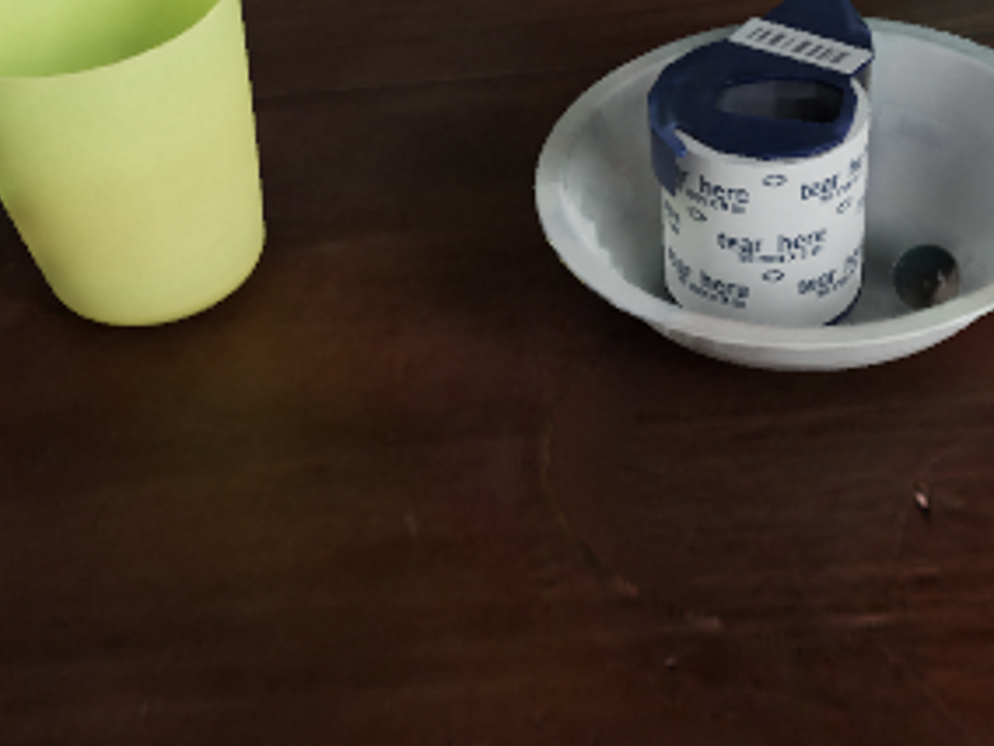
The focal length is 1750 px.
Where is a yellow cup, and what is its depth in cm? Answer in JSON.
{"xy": [155, 152], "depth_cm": 41.2}
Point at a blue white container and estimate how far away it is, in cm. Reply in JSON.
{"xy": [768, 232], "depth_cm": 40.6}
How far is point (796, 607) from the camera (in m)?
0.372
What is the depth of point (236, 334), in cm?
45.2
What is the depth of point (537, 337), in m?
0.442
